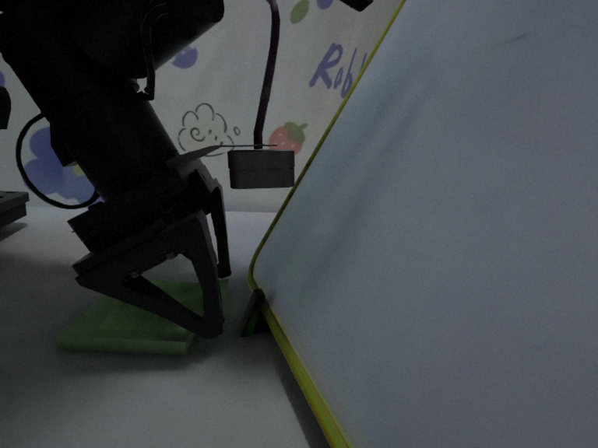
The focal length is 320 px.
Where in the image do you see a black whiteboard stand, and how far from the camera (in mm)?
[249,320], 221 mm

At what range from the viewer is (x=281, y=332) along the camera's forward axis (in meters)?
0.20

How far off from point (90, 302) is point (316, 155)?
217 millimetres

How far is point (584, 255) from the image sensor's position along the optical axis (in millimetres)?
90

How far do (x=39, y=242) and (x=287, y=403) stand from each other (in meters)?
0.36

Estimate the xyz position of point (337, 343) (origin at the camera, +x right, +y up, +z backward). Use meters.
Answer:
(0.019, -0.057, -0.154)

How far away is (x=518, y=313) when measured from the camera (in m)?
0.10

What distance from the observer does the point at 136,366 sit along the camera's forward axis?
18.6 centimetres

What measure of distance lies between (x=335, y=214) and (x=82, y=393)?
170 mm

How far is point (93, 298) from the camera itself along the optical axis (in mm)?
256

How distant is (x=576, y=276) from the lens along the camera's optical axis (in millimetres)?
89

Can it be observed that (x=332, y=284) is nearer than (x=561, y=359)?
No

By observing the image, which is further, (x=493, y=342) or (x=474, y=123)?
(x=474, y=123)

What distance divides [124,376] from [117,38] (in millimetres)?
176

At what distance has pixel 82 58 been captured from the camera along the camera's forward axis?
0.17 metres

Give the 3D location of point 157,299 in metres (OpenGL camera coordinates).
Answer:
(-0.080, -0.043, -0.182)

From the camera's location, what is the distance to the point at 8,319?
219 mm

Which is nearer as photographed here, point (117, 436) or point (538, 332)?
point (538, 332)
